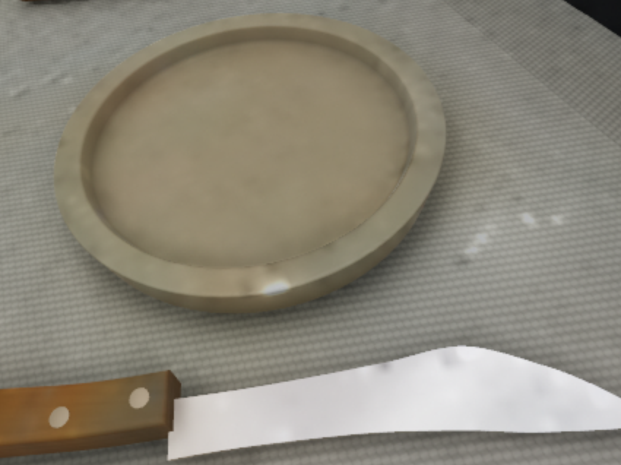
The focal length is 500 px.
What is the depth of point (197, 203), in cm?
15.6
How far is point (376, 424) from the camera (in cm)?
11.5
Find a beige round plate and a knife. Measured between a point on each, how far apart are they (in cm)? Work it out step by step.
Beige round plate: at (300, 113), depth ≈ 17.5 cm
Knife: at (414, 405), depth ≈ 11.7 cm
Difference in the image plane ≈ 8.5 cm
Depth difference = 17.5 - 11.7 = 5.8 cm
Total distance = sqrt(difference in the image plane^2 + depth difference^2) = sqrt(8.5^2 + 5.8^2) = 10.3 cm
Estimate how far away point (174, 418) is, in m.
0.119
